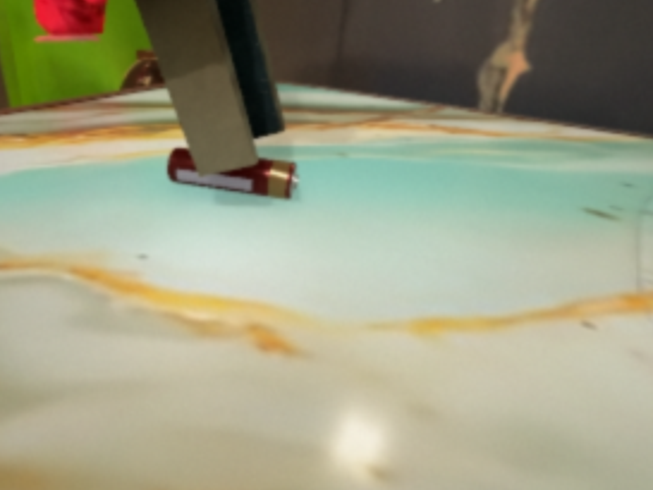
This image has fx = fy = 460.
Would you say the spot at column 154, row 65 or the spot at column 202, row 5 is farther from the camera?
1: the spot at column 202, row 5
2: the spot at column 154, row 65
2
Is the distance from the camera to the spot at column 223, row 82 smaller than the distance from the camera to the spot at column 254, row 32?
1: No
2: Yes
2
So how far away from us is the spot at column 171, row 13 in this picture?
1: 0.121 m
2: 0.059 m
1
How far away does the spot at column 192, row 8 sit from the point where this was shot?
1: 0.953 m
2: 0.478 m
3: 0.120 m
4: 0.240 m
3
the depth at the spot at column 70, row 15?
1: 1.203 m
2: 0.401 m
3: 0.694 m
4: 0.232 m
3
Estimate, in the real 3D scene, the distance from the spot at column 192, row 8 to the spot at column 70, row 15.
1: 1.526 m
2: 0.776 m
2
What distance is there between the spot at column 202, row 5 and the spot at column 154, row 65?
1: 4.553 m
2: 1.166 m
3: 2.304 m
2
